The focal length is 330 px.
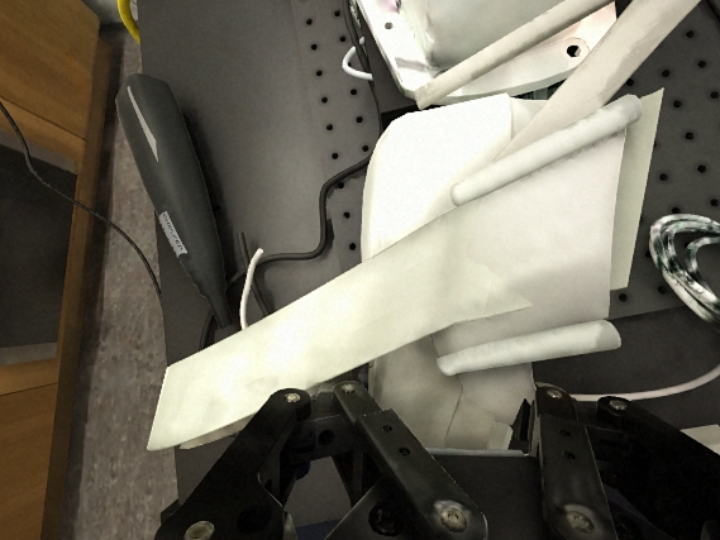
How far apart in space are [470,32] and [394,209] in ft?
0.42

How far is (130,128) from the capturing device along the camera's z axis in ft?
0.86

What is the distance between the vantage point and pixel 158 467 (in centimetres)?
106.7

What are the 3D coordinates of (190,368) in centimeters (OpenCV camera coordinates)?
(-7.9, 4.6, 15.8)

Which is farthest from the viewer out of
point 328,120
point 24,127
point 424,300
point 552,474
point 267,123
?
point 24,127

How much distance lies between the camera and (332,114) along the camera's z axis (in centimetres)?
26.7

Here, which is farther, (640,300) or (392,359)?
(640,300)

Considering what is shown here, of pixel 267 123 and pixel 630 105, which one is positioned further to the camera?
pixel 267 123

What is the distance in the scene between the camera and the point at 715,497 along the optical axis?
8.0 cm

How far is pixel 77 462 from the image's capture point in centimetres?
110.9

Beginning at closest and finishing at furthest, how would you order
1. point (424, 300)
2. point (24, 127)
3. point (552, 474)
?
point (552, 474) < point (424, 300) < point (24, 127)

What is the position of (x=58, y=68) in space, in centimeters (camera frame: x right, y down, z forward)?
(-90.8, -61.0, 100.3)

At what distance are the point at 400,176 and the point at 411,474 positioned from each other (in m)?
0.10

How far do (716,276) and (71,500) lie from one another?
162.4 centimetres

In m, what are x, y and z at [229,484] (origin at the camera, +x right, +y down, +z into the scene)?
(-0.029, 0.049, 0.077)

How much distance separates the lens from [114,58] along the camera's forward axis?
1.26m

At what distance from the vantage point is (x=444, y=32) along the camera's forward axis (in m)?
0.18

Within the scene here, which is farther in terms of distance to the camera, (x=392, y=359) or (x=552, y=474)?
(x=392, y=359)

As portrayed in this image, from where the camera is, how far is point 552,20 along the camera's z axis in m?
0.13

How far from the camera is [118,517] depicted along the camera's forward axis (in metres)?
1.07

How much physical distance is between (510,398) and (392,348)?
5.0 centimetres

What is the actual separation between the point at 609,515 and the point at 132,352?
1.34 meters

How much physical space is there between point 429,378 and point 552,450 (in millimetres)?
55
